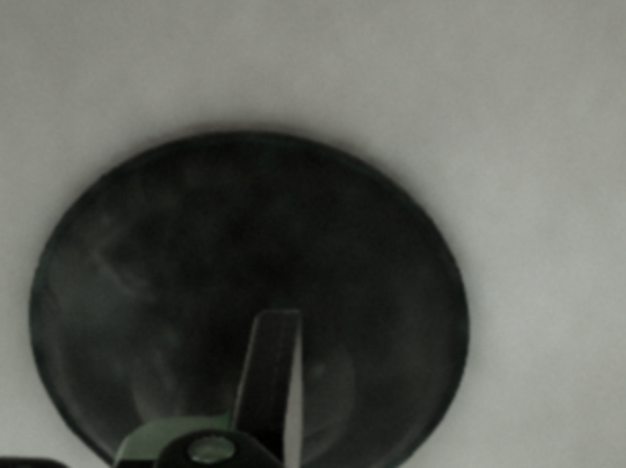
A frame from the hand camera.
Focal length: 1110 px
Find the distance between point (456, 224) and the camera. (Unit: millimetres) Approximately 231 mm
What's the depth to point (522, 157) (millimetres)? Approximately 224 mm
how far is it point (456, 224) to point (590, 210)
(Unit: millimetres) Approximately 28 mm
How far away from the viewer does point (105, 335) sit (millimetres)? Approximately 226 mm
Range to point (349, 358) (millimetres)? Approximately 221 mm
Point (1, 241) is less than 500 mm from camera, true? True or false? True
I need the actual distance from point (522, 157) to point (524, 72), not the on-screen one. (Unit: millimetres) Approximately 18 mm
